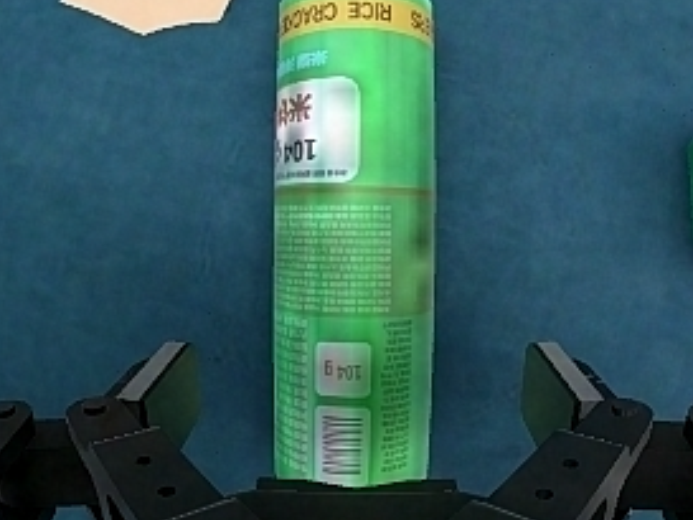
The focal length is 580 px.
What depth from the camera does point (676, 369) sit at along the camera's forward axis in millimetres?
265

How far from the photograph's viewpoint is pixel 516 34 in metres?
0.259

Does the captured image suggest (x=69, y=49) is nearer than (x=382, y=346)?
No

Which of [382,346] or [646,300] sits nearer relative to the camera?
[382,346]

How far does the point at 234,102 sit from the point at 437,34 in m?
0.104

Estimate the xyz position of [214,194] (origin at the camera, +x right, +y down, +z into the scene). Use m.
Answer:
(-0.063, -0.031, 0.268)

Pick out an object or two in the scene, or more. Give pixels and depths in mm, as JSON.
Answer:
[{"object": "green canister", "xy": [351, 305], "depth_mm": 203}]

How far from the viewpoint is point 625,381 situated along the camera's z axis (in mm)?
267

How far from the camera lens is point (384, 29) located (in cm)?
19.9

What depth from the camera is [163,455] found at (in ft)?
0.263

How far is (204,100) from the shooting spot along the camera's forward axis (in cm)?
26.6

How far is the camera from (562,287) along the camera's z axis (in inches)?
10.44

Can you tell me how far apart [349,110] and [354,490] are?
0.145 m

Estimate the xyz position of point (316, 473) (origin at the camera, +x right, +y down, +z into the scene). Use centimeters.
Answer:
(-1.1, 8.1, 21.0)

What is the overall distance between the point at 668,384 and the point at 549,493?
243 millimetres

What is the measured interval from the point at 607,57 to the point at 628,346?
146 mm

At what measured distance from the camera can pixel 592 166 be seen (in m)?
0.261
